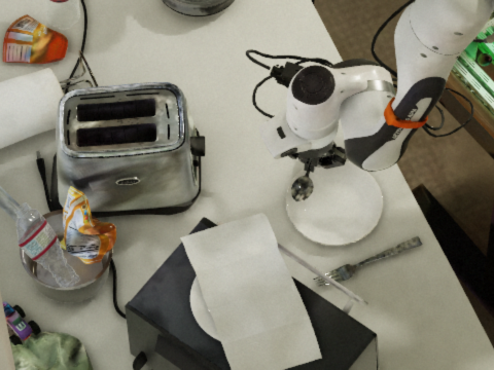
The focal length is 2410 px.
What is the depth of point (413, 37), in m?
3.743
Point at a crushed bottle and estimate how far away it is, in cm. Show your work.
Pixel: (49, 256)
Opposite edges: (30, 257), (57, 237)
Span in the image = sqrt((57 - 30)^2 + (257 - 237)^2) = 34 px
Actual span: about 6.0 cm
Depth = focal length * actual span / span in the image = 2410 * 6.0 / 34 = 425.3 cm
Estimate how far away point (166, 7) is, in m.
4.453
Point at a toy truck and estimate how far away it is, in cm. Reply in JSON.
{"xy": [28, 328], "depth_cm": 409.5}
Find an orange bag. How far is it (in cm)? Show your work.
Pixel: (39, 41)
Opposite edges: (4, 39), (67, 39)
Span in the image = 67 - 4 = 63 px
Actual span: about 11.7 cm
Depth = focal length * actual span / span in the image = 2410 * 11.7 / 63 = 447.6 cm
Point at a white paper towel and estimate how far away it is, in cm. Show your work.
Pixel: (239, 306)
Opposite edges: (211, 313), (293, 281)
Span in the image = sqrt((293 - 211)^2 + (313 - 281)^2) = 88 px
Actual span: about 14.6 cm
Depth = focal length * actual span / span in the image = 2410 * 14.6 / 88 = 399.8 cm
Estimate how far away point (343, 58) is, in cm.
527.7
